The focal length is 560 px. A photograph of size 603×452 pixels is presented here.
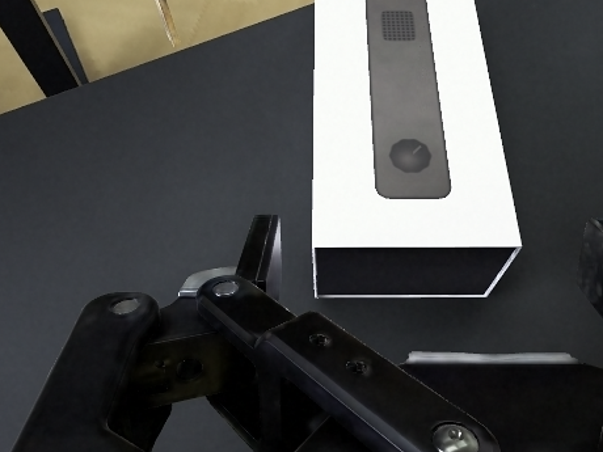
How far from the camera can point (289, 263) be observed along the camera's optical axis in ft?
0.716

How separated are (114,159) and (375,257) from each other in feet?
0.420

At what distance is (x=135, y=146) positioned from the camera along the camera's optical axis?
9.71 inches

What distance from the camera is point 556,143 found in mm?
239

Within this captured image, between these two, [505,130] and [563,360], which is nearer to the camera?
[563,360]

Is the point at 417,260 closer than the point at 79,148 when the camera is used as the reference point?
Yes

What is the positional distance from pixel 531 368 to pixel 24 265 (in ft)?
0.635

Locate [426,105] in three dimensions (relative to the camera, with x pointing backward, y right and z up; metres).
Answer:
(-0.194, 0.044, 0.043)

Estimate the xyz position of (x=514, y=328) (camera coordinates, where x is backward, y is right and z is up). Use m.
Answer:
(-0.203, 0.078, -0.037)

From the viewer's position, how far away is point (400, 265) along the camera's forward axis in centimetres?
18.4

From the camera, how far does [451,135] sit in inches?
7.41

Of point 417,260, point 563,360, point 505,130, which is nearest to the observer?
point 563,360

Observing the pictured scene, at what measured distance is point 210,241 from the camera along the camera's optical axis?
22.4 cm

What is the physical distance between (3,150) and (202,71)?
9.2 cm

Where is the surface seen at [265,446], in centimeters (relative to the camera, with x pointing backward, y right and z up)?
(-10.6, -0.6, -4.0)

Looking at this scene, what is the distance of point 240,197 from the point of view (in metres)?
0.233

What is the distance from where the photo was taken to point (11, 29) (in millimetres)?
906

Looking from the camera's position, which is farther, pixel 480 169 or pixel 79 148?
pixel 79 148

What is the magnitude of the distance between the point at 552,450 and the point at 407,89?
144 mm

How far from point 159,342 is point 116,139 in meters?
0.161

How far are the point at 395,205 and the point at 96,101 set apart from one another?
156 mm

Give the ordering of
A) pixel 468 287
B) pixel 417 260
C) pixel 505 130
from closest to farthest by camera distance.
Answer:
pixel 417 260 → pixel 468 287 → pixel 505 130

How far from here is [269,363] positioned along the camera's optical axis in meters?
0.096
